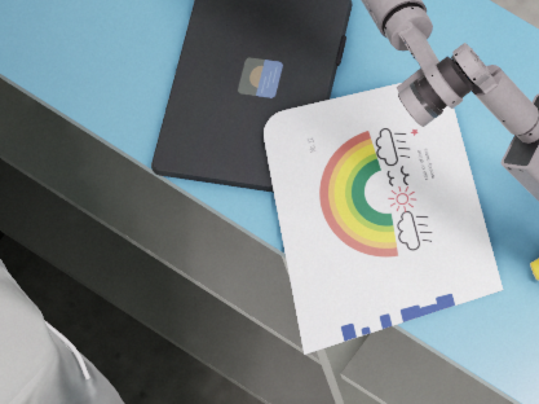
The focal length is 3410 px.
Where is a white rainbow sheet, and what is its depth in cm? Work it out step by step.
Position in the image: (347, 254)
Opposite edges: (281, 235), (474, 183)
Span in pixels = √((474 − 281)² + (235 − 183)²) = 200 px
Physical span ≈ 23.3 cm
Depth = focal length × physical span / span in pixels = 3410 × 23.3 / 200 = 397.3 cm
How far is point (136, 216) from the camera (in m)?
4.479
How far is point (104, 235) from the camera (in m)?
4.885
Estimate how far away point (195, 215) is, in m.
4.472
